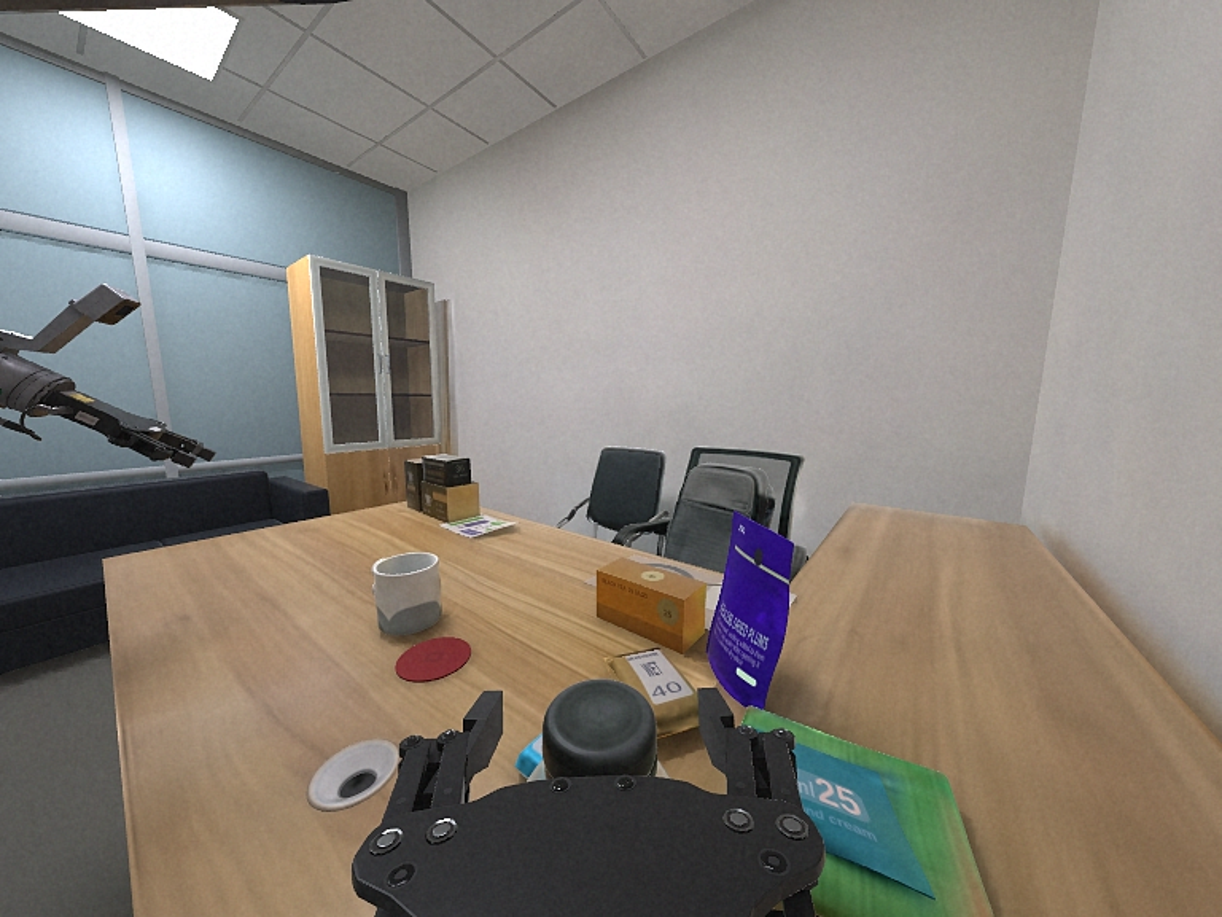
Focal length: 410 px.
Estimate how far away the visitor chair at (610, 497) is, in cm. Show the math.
Real size ≈ 43.2 cm
Opposite edges: (607, 446), (612, 529)
Size in pixels = √((612 - 607)² + (529 - 446)²) = 83 px
Distance = focal length · real size / size in pixels = 410 · 43.2 / 83 = 213.4 cm
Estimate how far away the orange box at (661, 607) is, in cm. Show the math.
Real size ≈ 16.6 cm
Opposite edges: (596, 588), (704, 621)
Size in pixels = √((704 - 596)² + (621 - 588)²) = 113 px
Distance = focal length · real size / size in pixels = 410 · 16.6 / 113 = 60.2 cm
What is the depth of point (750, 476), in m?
1.40
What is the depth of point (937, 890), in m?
0.26
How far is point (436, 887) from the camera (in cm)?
7.1
